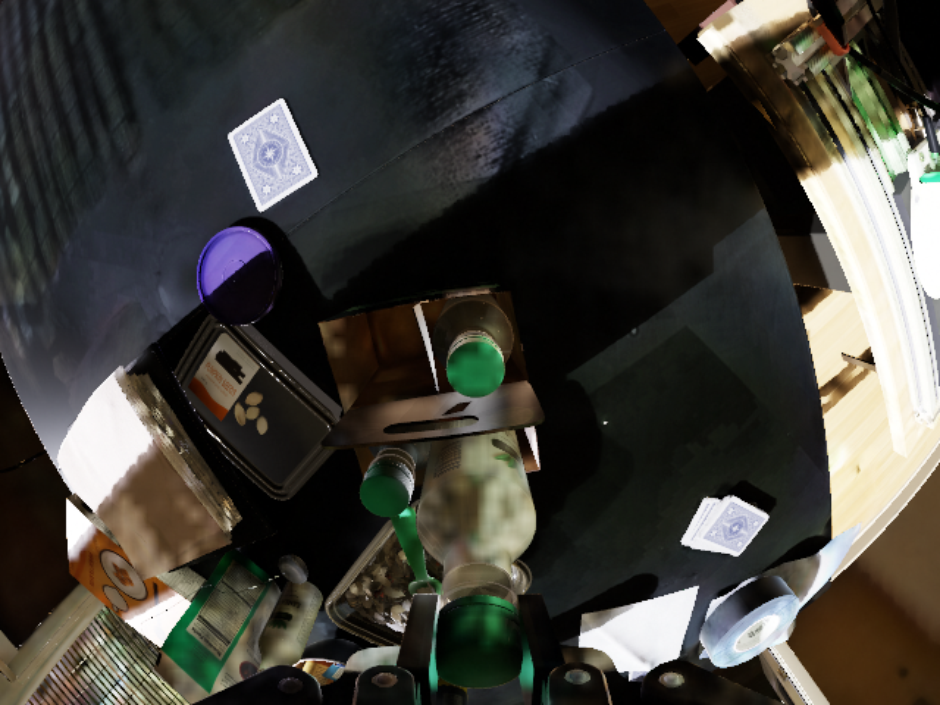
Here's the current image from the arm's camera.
Q: fingertips to the bottle located at (288, 630), full move in tool frame pls
I need it in inches. Roughly is fine. Digits only. Count right and down and forward as positive.
A: -7, 7, 9
Q: What's the horizontal offset of the purple round lid located at (244, 290) from the tool tip in this view (inches)? Roughly is fine. Digits only. Count right as positive.
A: -8
Q: In the hand cam, gripper up or down to aim squarely at the purple round lid located at (244, 290)?
A: up
Q: please estimate depth for the purple round lid located at (244, 290)
I need it in inches. Roughly is fine. Digits only.
A: 13
